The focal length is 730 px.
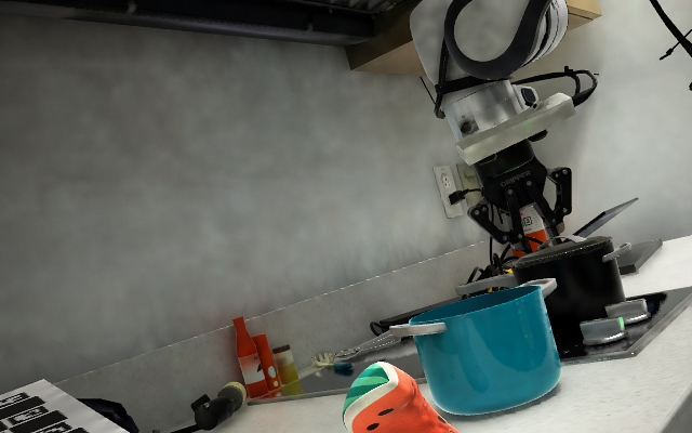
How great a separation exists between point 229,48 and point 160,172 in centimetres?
27.6

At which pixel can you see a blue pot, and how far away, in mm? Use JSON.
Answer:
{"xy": [465, 338], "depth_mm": 557}

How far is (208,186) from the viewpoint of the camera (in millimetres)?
1054

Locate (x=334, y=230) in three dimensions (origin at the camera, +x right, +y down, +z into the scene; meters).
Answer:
(-0.020, 0.023, 1.249)

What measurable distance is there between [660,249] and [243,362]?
2.840ft

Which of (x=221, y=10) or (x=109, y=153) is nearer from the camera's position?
(x=109, y=153)

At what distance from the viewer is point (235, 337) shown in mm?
1002

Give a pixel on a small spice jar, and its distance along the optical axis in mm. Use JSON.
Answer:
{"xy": [284, 350], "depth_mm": 1011}

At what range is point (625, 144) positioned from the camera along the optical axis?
1619 mm

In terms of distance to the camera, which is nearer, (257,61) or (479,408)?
(479,408)

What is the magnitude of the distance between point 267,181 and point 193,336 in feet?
0.963

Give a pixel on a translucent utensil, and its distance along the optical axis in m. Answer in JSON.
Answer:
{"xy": [376, 341], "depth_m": 1.073}

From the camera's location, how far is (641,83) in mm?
1584

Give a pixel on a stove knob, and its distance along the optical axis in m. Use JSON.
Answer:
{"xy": [594, 330], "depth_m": 0.694}

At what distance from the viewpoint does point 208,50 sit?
112.3 cm

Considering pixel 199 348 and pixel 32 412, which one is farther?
pixel 199 348

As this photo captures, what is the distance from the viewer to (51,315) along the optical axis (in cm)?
82.6

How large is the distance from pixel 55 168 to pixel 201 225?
221 millimetres

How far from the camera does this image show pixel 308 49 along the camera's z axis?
1320 millimetres

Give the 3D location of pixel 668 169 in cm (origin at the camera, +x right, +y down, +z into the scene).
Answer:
(69.8, -10.2, 157.2)

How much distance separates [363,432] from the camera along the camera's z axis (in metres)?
0.472
